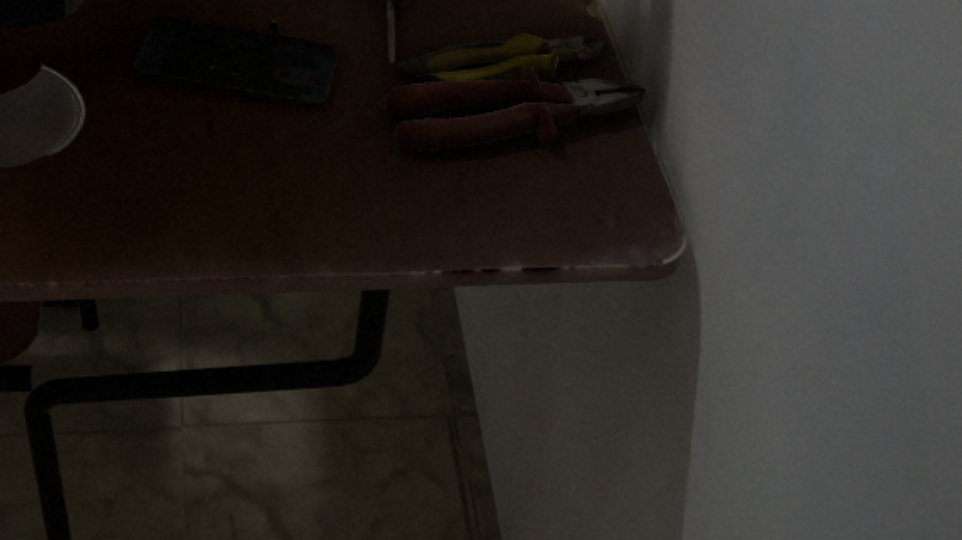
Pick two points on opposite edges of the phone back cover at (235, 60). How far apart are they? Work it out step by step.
Physical size ≈ 14.1 cm
Opposite edges: (141, 45), (331, 76)
Size in pixels = √((331 - 141)² + (76 - 45)²) = 193 px
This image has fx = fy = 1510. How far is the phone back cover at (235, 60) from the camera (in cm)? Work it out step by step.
Depth = focal length · physical size / size in pixels = 1510 · 14.1 / 193 = 110.3 cm
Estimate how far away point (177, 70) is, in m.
1.090
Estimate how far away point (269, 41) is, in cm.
112.5
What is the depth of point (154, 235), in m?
0.968
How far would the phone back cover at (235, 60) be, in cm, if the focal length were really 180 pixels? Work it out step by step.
Depth = focal length · physical size / size in pixels = 180 · 14.1 / 193 = 13.2 cm
